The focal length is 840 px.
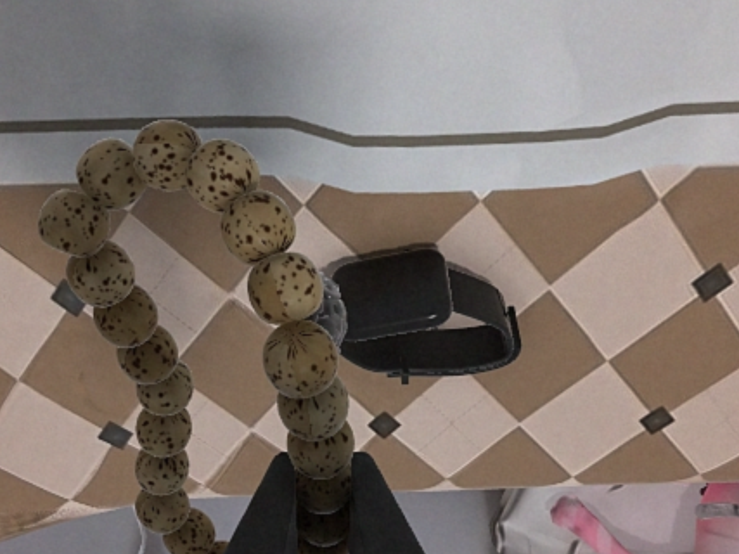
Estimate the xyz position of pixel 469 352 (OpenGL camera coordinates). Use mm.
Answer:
(38, -29, -326)

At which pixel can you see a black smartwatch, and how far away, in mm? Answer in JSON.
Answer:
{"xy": [393, 314], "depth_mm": 281}

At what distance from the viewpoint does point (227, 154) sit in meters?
0.109

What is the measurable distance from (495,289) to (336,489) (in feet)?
0.664

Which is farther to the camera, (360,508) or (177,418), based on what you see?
(177,418)

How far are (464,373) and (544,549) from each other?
26.24 inches

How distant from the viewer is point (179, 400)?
13.8cm

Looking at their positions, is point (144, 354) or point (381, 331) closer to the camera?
point (144, 354)

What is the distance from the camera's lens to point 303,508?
128 mm

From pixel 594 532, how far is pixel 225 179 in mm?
823

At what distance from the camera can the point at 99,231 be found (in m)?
0.115

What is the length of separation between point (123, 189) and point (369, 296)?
17.9 centimetres

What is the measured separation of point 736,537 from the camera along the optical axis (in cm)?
80.2

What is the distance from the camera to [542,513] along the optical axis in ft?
2.961

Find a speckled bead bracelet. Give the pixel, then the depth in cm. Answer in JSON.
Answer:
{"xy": [314, 378], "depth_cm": 10.4}

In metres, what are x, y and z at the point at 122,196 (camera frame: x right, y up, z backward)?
(-0.034, 0.011, -0.114)

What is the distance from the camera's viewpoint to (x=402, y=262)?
11.69 inches

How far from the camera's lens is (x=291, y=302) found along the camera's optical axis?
10.5cm
